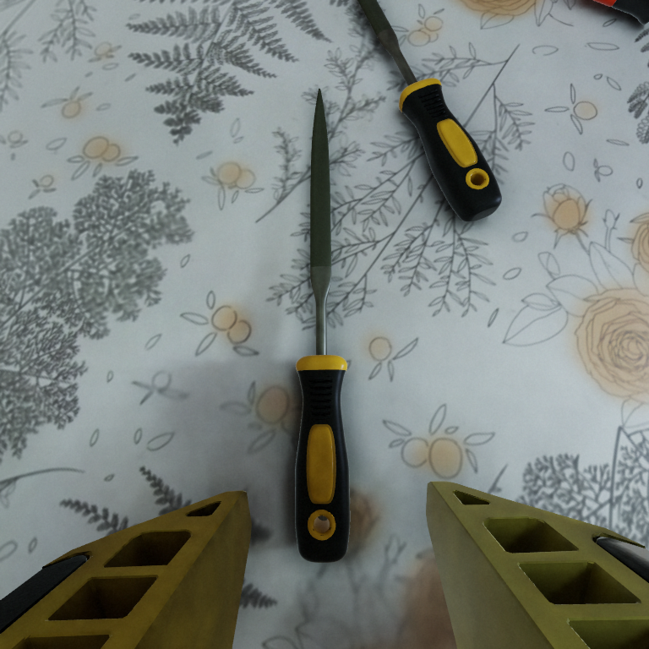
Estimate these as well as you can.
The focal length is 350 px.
Straight-line distance, the long yellow black file at 439,133 to the spot at pixel 210,555?
Options: 14.5 cm | 7.7 cm
Answer:
14.5 cm
Tell me if the long yellow black file at 439,133 is beyond 9 cm from the camera.
Options: No | Yes
Answer:
Yes
Distance, the spot at pixel 162,367 to the spot at pixel 76,193?
Options: 8.4 cm | 4.2 cm | 16.6 cm
Answer:
8.4 cm
